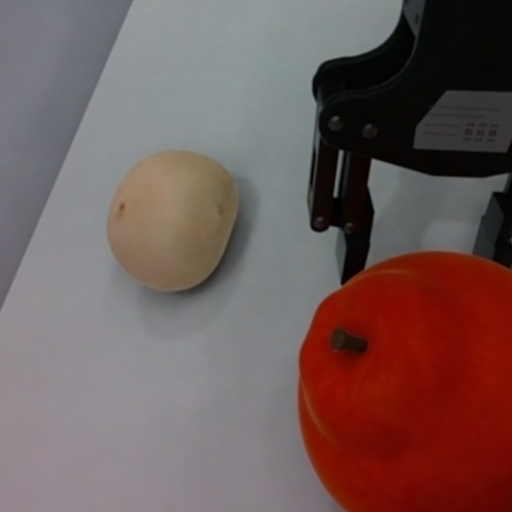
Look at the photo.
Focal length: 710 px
In the real world, how wide is the beige round food? Round it.
0.05 m
What's the depth to the red orange round fruit? Round it.
0.17 m
How far do you reckon the red orange round fruit at pixel [423, 376] is from the beige round food at pixel [182, 188]? Round it.
0.15 m
